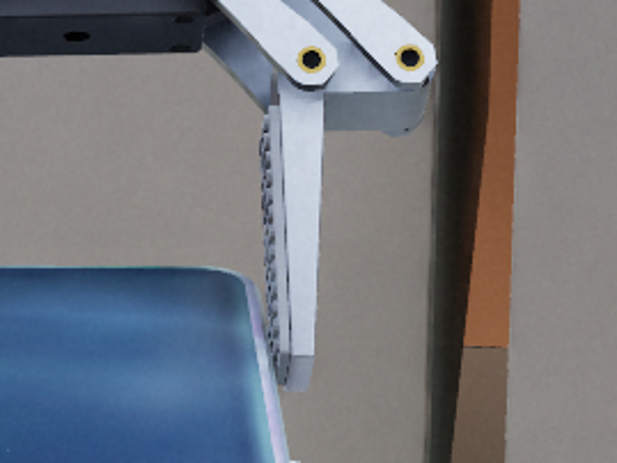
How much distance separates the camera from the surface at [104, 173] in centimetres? As far as I can tell, the surface at [104, 173] is 250.8 cm from the camera.
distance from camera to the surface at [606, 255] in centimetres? The distance from the camera to the surface at [606, 255] comes out to 244.3 cm.
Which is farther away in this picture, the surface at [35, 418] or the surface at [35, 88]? Of the two, the surface at [35, 418] and the surface at [35, 88], the farther is the surface at [35, 88].
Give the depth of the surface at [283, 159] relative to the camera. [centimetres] Looking through the camera, the surface at [283, 159] is about 119.1 cm away.
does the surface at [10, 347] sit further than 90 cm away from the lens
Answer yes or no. yes
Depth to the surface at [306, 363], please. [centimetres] The surface at [306, 363] is at a depth of 118.1 cm.
